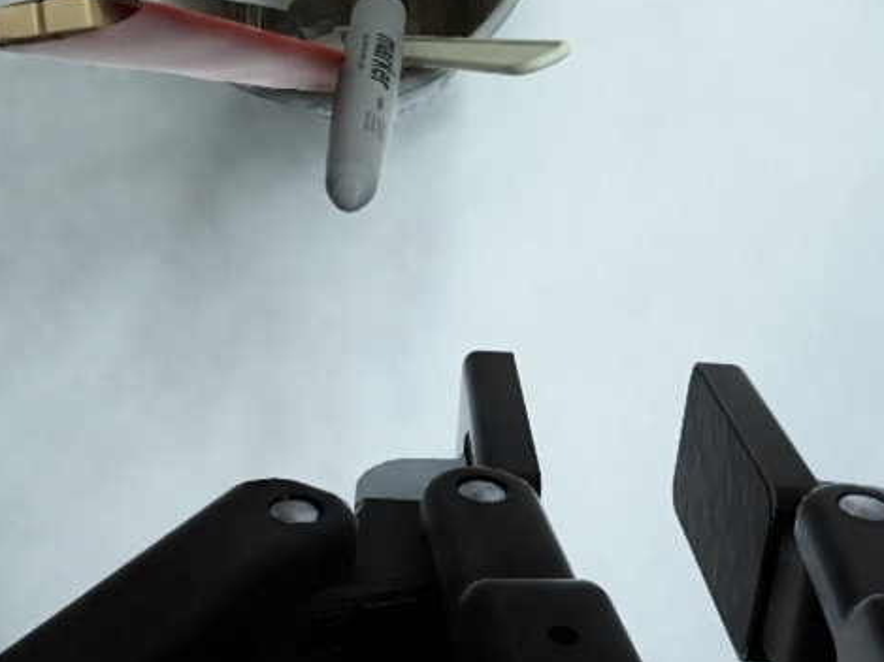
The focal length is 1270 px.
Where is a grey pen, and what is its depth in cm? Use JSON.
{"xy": [370, 123], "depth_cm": 21.4}
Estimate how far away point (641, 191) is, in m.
0.37
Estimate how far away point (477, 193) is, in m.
0.37
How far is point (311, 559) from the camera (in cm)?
11.3
